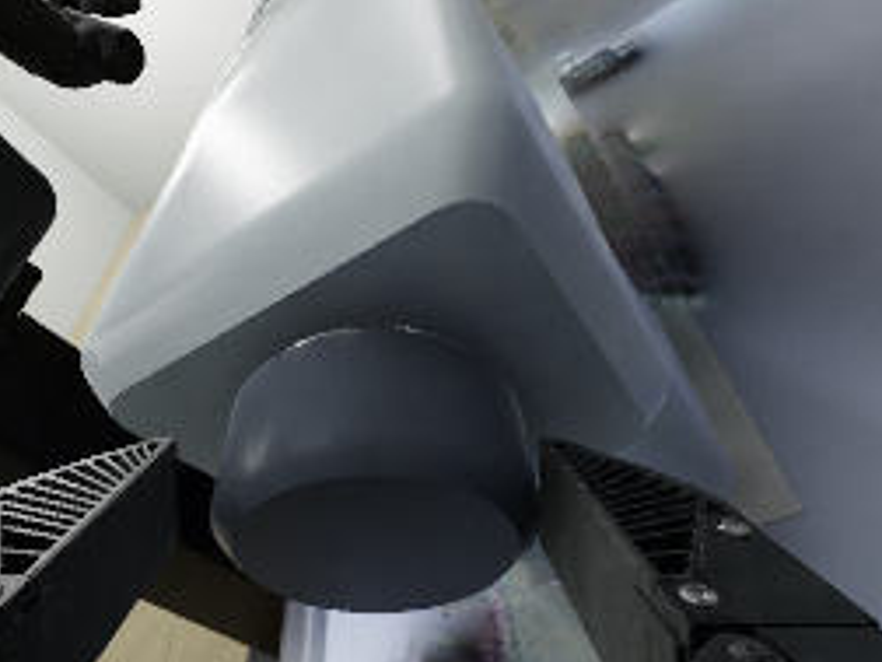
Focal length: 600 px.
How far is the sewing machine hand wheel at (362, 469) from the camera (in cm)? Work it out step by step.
Real size ≈ 6.6 cm
Endpoints: (220, 469), (532, 469)
Size in the image = 532 - 220 = 312 px
Distance = focal length · real size / size in the image = 600 · 6.6 / 312 = 12.7 cm
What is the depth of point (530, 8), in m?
0.76
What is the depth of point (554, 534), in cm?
13.2
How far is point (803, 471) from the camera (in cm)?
26.3
